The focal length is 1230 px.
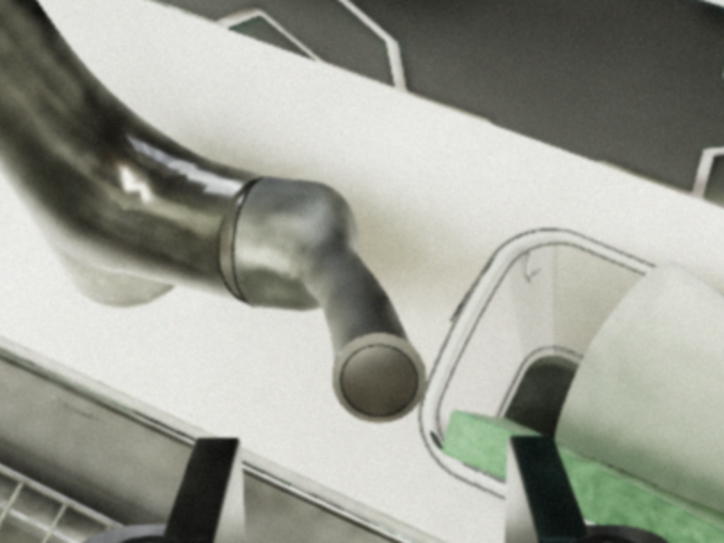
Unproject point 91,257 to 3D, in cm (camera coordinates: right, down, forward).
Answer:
(-8.2, -0.4, 37.4)

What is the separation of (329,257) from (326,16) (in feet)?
0.435

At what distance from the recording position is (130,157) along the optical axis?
1.129 feet

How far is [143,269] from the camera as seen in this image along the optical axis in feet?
1.185

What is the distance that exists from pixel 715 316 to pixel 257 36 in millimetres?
206

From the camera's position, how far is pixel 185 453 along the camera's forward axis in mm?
427

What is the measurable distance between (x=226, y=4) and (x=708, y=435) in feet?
0.729

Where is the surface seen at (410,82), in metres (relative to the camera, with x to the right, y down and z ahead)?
(0.016, -0.064, 0.424)

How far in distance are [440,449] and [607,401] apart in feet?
0.191

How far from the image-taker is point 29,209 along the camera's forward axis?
36.6 cm

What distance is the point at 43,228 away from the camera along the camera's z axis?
14.69 inches

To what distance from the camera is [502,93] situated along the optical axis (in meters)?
0.401

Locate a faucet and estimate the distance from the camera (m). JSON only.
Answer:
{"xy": [86, 146], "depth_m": 0.337}

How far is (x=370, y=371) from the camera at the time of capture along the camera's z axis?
0.793ft

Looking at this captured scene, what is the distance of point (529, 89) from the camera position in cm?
39.1
